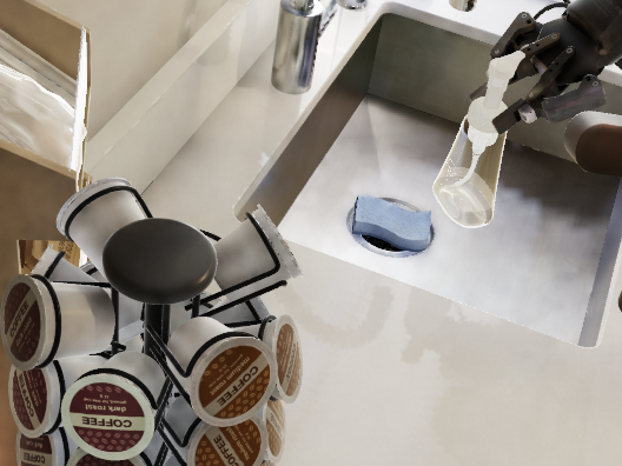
As seen in the photo, which lies farther from the camera: the point at (442, 312) or the point at (235, 398)?
The point at (442, 312)

Measure the straight-line distance from the point at (32, 214) to the coffee pod holder near (134, 255). [cm]
12.1 centimeters

What's the straight distance from the point at (120, 341) over to the point at (451, 274)? [cm]
75.9 centimeters

Please identify which of the coffee pod holder near (134, 255) and the point at (120, 341) is nearest the camera.
The coffee pod holder near (134, 255)

